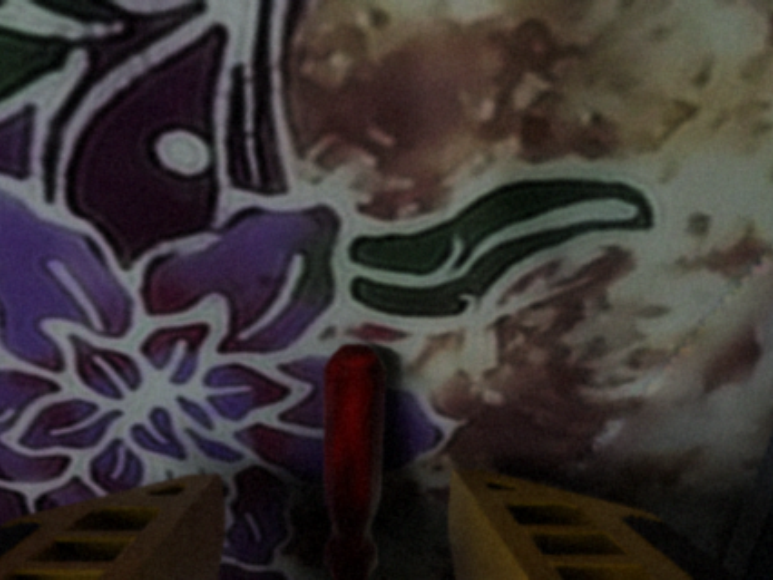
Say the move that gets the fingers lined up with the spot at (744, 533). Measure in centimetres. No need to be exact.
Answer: right by 8, then down by 1
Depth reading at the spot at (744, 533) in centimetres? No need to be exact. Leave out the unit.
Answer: 15
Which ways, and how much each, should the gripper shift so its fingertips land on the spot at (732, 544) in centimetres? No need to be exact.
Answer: right by 8, then down by 2, then forward by 1
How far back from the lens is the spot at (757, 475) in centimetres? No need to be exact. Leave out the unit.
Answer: 14
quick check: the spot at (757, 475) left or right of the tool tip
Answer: right
